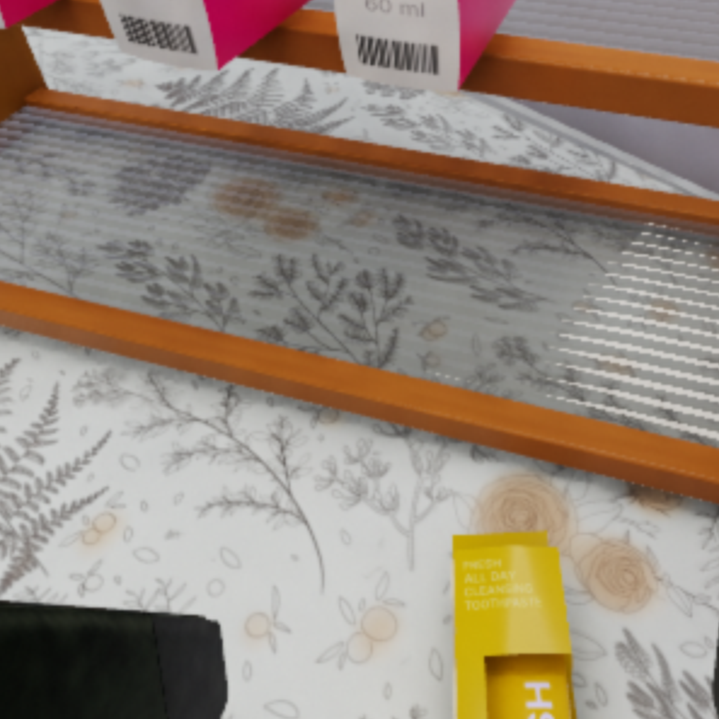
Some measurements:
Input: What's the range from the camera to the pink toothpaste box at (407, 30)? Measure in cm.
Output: approximately 19.1 centimeters
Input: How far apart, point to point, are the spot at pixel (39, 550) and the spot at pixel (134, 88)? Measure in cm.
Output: approximately 36.6 centimeters
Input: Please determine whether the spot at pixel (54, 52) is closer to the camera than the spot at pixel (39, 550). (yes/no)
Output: no
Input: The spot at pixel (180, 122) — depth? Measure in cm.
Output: approximately 46.9 centimeters
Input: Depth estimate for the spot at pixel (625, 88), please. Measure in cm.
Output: approximately 20.4 centimeters
